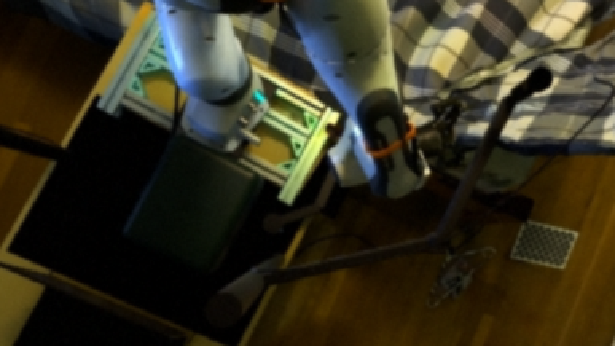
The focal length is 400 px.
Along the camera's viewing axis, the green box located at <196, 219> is 96.0 centimetres out.
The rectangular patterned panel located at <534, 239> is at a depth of 171.5 centimetres.
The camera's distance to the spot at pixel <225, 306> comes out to 39.3 centimetres.
